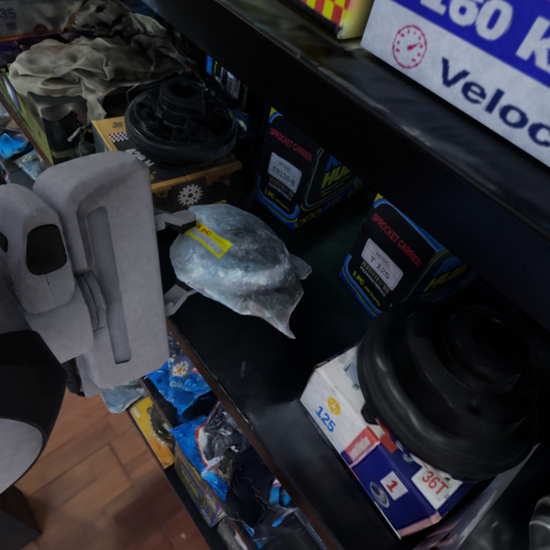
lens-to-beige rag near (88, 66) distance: 50.6 centimetres.
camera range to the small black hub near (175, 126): 45.6 centimetres.
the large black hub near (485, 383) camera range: 27.2 centimetres.
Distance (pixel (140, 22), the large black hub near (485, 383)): 59.1 centimetres.
